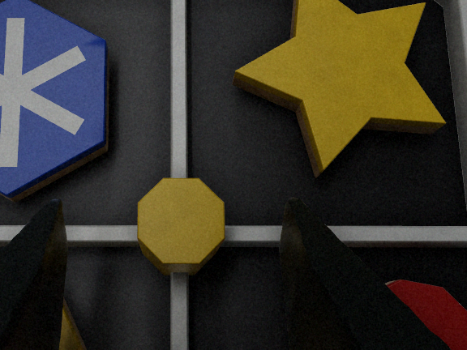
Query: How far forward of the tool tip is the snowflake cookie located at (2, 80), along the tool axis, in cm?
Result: 3.0 cm
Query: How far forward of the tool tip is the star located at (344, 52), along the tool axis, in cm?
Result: 3.4 cm
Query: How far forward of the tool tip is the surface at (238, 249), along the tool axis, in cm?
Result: 1.2 cm
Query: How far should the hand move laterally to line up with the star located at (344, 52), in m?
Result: Right by 0.031 m
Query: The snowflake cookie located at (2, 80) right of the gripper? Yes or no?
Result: No
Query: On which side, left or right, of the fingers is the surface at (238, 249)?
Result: Right
